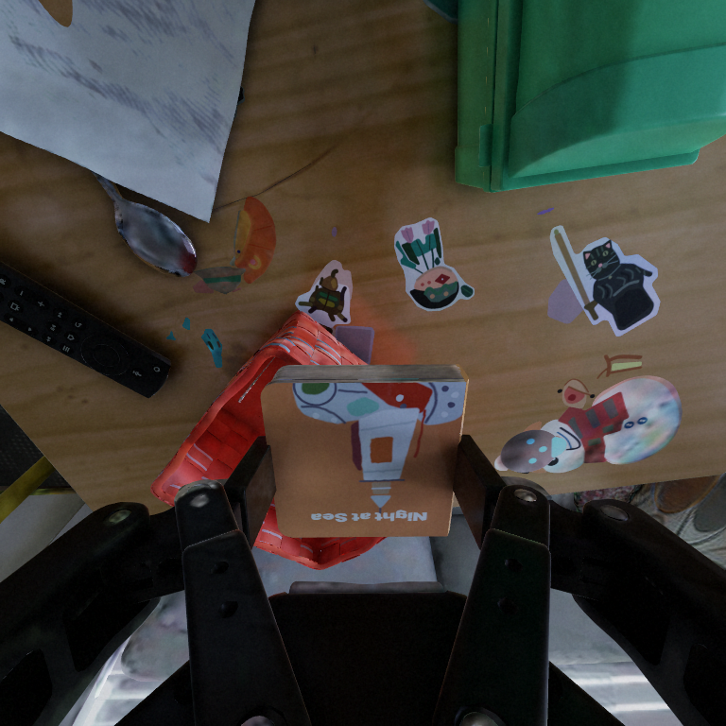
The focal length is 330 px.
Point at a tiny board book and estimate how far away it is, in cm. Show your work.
Position in the image: (367, 455)
Opposite edges: (271, 451), (457, 450)
Span in pixels = sqrt((457 - 271)**2 + (451 - 450)**2) = 186 px
Real span ~ 6.8 cm
Distance = focal length * real span / span in pixels = 330 * 6.8 / 186 = 12.1 cm
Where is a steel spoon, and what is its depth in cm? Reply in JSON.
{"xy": [167, 250], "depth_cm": 19.9}
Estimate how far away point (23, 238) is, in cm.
20.7
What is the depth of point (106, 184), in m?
0.184
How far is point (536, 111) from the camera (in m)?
0.106
